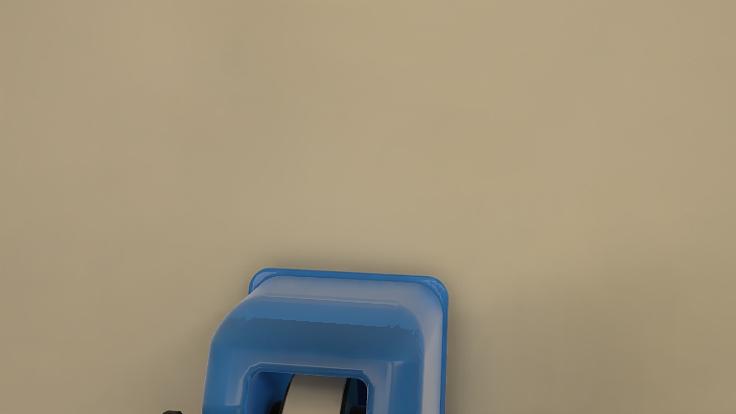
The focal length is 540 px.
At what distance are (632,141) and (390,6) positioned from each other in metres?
0.078

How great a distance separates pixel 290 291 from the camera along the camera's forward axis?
12.0 centimetres

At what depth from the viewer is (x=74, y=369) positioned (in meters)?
0.152

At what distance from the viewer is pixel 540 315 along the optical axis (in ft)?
0.475

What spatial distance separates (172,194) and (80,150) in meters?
0.031

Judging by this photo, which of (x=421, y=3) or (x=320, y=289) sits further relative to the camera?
(x=421, y=3)

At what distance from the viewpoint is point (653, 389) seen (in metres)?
0.141

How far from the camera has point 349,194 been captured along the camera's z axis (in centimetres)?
15.3

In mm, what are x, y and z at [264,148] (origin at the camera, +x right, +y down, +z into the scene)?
(-30, -17, 156)

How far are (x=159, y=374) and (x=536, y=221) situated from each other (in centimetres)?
11.2

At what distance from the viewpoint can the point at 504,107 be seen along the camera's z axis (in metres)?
0.153

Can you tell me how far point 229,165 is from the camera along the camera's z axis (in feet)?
0.513

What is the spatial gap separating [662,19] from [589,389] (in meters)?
0.104

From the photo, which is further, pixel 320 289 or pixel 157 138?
pixel 157 138

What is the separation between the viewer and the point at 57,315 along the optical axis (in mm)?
154

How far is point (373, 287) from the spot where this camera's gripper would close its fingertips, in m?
0.037

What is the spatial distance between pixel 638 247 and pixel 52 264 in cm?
16.4

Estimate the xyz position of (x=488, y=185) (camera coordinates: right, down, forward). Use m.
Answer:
(0.033, -0.006, 0.150)

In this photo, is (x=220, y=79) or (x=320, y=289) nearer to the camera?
(x=320, y=289)

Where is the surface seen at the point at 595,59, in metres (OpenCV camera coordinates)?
(0.064, -0.041, 0.153)

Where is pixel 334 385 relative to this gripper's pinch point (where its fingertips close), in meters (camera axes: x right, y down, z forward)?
(-0.008, -0.012, -0.002)

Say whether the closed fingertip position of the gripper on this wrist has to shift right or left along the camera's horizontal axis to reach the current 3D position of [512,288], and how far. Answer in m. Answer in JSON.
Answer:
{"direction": "right", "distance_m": 0.038}

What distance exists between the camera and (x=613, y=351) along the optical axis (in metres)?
0.142
